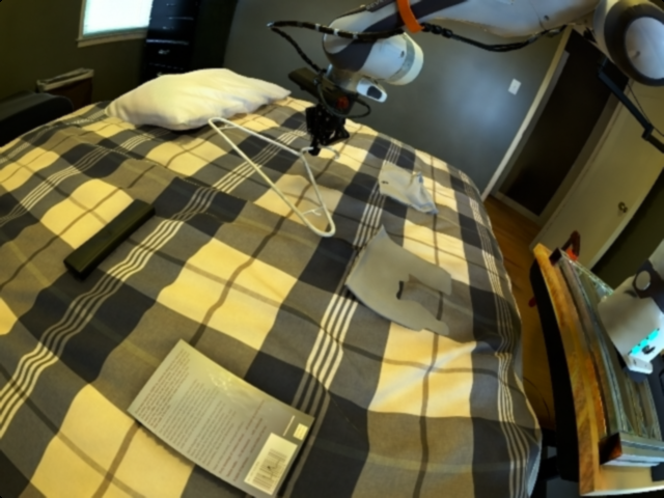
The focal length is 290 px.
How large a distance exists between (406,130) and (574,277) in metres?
1.926

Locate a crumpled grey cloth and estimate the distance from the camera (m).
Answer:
(413,198), 0.722 m

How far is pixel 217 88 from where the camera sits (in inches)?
28.82

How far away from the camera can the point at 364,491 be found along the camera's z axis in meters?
0.230

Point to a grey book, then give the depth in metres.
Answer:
[212,418], 0.232 metres

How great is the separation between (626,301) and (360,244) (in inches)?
20.83

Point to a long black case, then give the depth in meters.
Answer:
[90, 255], 0.317 meters

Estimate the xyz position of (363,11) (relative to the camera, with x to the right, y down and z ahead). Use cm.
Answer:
(4.4, -32.9, 29.8)

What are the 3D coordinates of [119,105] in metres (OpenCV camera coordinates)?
(-0.645, -0.437, 0.619)

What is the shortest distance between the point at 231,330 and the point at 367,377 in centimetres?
18.2

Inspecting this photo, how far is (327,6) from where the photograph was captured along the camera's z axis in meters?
1.661

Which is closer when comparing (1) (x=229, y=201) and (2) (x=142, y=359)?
(2) (x=142, y=359)

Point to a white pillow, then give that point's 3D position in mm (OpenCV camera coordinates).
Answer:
(204,95), at (-362, -436, 675)

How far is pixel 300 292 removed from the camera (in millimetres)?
415

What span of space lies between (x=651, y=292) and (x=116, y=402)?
76.7cm

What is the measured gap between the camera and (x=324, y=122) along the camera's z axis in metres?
0.564

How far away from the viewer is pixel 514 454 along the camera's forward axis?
26.2 centimetres

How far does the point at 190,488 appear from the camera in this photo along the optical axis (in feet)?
0.630

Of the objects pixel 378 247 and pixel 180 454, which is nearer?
pixel 180 454

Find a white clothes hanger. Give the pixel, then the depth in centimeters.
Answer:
(253, 166), 48.8 centimeters

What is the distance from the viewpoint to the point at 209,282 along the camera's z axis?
0.371m

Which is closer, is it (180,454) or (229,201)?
(180,454)

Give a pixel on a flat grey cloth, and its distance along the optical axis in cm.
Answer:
(379,295), 43.4 cm
